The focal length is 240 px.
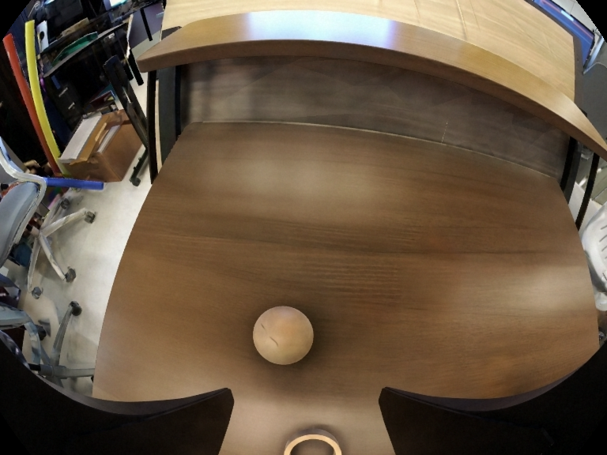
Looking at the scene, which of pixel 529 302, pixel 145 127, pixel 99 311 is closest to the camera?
pixel 529 302

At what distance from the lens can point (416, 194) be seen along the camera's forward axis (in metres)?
0.24

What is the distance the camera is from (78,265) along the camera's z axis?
0.90 m

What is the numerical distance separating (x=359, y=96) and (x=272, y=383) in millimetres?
318

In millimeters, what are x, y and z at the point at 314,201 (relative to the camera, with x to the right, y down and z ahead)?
(10, -25, 234)

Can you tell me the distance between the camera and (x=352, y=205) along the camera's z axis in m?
0.23

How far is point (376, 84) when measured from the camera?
10.37 inches

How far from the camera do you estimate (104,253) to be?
0.94 meters

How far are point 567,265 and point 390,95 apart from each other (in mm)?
344

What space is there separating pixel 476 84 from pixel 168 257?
32.2cm

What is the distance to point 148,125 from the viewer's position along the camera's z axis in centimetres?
22.2

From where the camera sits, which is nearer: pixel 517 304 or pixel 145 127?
pixel 517 304

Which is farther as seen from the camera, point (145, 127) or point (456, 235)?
point (145, 127)

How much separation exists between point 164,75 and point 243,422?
0.39 meters

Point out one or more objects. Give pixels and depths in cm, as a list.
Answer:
- wooden ring (308, 432): 13.0 cm
- wooden sphere (271, 336): 13.8 cm

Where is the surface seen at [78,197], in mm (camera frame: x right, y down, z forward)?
(-1469, -194, 1113)

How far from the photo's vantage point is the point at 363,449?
0.420 ft

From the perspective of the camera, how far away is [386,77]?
0.847 ft
